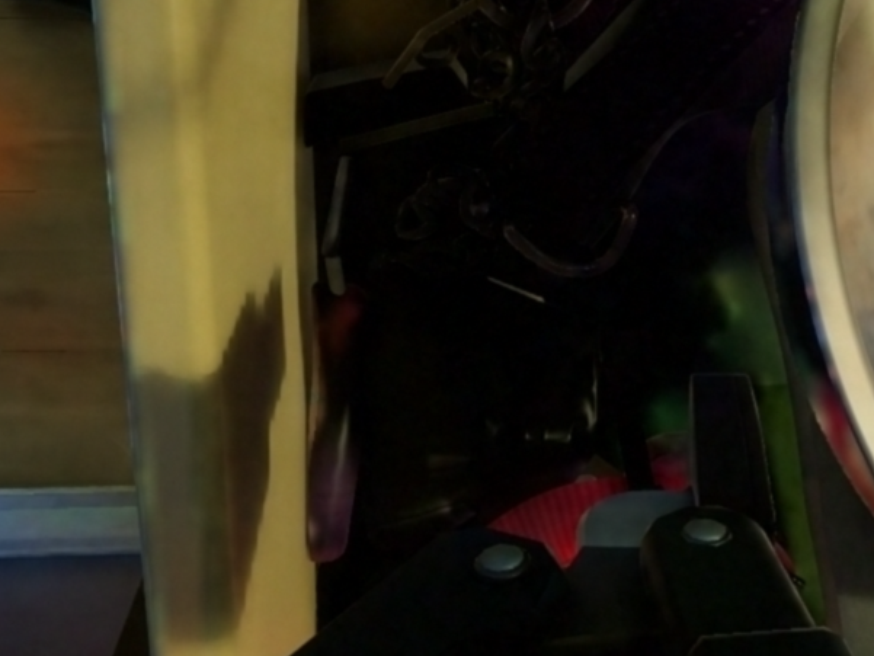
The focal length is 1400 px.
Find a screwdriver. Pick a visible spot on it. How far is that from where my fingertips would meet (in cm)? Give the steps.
Where the fingertips would meet: pixel (867, 452), depth: about 17.1 cm
Screwdriver: pixel (343, 442), depth: about 31.7 cm
Ahead = object depth - fingertip depth = 31.7 - 17.1 = 14.6 cm
Right of the fingertips: about -9.0 cm
Down from the fingertips: about 1.4 cm
Distance = sqrt(ahead^2 + right^2 + down^2) = sqrt(14.6^2 + (-9.0)^2 + 1.4^2) = 17.2 cm
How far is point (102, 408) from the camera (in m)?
1.191
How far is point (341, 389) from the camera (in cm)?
31.6
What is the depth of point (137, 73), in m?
0.177
